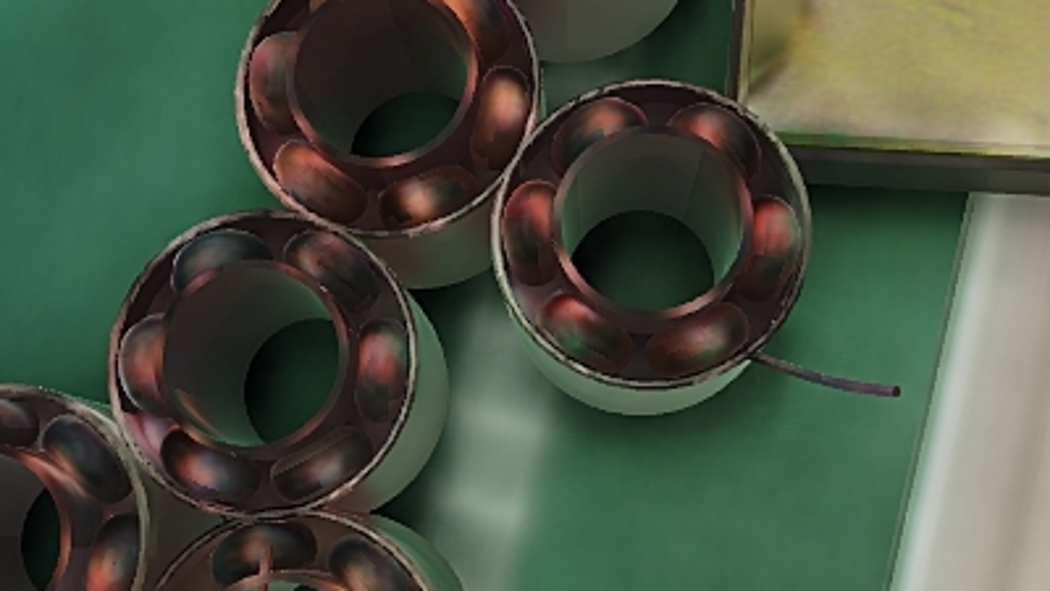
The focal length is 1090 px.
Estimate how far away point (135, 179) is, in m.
0.193
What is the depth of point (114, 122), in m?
0.195
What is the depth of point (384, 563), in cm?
14.8
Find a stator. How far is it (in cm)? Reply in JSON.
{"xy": [329, 30], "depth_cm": 15.9}
